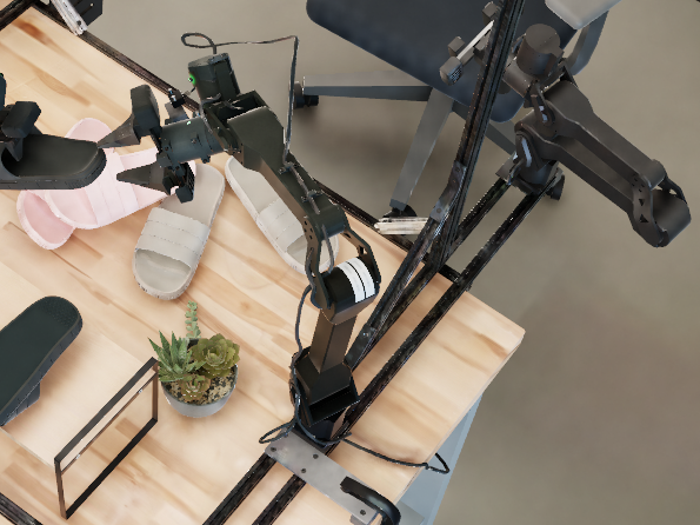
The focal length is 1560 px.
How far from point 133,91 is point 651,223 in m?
0.829

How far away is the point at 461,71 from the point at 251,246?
1.447 feet

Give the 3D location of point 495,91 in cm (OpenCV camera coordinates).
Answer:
(20.3, -23.8, 215.5)

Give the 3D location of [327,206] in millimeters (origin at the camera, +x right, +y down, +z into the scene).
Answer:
(-28, -71, 1986)

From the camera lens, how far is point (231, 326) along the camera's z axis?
7.940 feet

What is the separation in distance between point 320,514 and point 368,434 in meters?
0.150

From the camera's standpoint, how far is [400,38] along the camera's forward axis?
316.0 cm

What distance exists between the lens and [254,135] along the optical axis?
6.733ft

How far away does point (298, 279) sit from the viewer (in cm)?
248.2

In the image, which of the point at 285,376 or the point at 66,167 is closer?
the point at 66,167

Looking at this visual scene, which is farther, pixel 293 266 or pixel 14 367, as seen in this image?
pixel 293 266

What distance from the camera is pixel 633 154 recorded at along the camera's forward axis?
7.895 ft

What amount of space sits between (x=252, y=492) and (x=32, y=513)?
1.015ft

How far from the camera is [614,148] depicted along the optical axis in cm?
240.7

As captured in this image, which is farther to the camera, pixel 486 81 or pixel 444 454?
pixel 444 454

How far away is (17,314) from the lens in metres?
2.220

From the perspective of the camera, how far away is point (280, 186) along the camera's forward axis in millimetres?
2021
